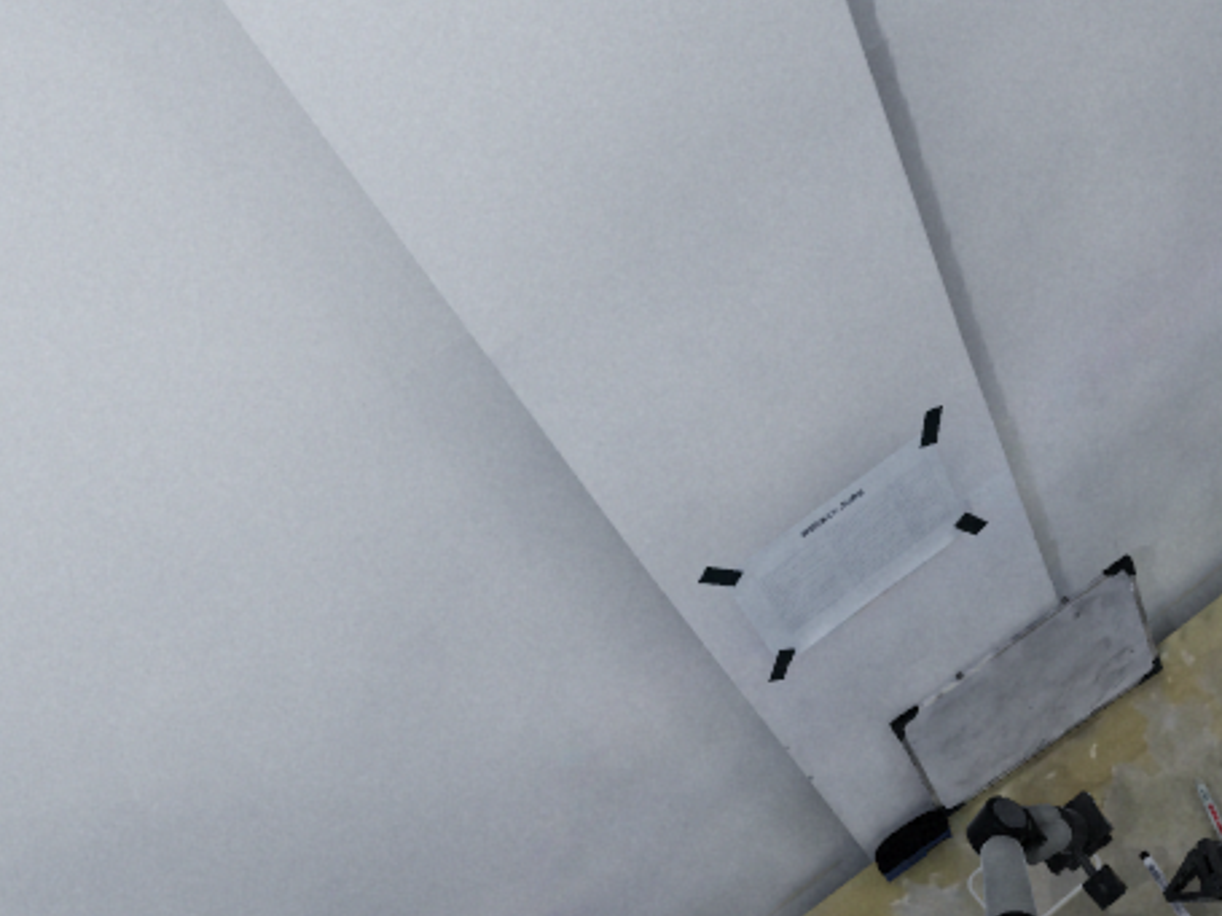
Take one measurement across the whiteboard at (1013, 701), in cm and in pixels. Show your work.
True span ≈ 39.9 cm
Opposite edges: (916, 769), (1143, 612)
Span in the image = √((1143 − 916)² + (769 − 612)²) = 276 px
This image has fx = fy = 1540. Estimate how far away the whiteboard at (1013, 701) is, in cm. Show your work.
Depth = focal length × true span / span in the image = 1540 × 39.9 / 276 = 222.6 cm
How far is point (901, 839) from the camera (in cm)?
227.1
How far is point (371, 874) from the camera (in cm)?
175.2
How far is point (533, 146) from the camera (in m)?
1.23
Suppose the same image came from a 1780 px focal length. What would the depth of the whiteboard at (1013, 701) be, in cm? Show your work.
Depth = focal length × true span / span in the image = 1780 × 39.9 / 276 = 257.3 cm
